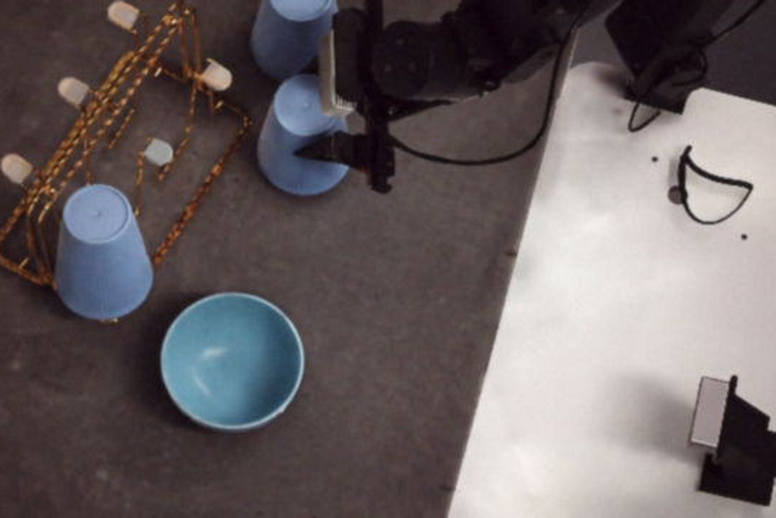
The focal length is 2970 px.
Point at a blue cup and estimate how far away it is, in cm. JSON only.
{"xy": [108, 288], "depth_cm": 247.1}
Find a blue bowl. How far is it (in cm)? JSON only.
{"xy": [239, 338], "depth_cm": 254.5}
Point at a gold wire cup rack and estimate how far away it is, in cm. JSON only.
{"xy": [127, 15], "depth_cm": 249.7}
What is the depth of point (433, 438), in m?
2.53
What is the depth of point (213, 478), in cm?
251.5
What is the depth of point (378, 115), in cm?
245.1
